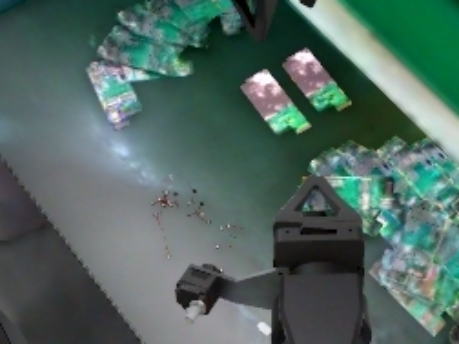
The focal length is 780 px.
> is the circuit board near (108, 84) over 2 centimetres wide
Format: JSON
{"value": true}
